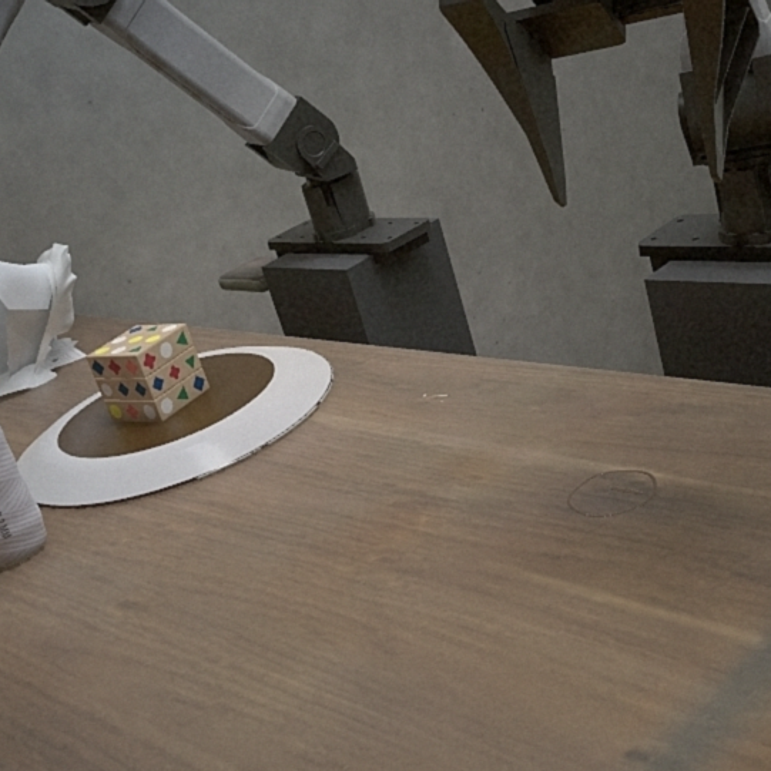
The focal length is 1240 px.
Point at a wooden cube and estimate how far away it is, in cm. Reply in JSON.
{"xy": [171, 374], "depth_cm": 93.2}
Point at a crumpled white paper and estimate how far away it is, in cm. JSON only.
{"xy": [44, 304], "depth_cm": 115.0}
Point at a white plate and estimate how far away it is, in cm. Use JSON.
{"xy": [103, 453], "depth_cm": 90.0}
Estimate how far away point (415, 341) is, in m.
1.311
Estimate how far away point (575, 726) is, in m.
0.516
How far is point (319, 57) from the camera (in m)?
1.884
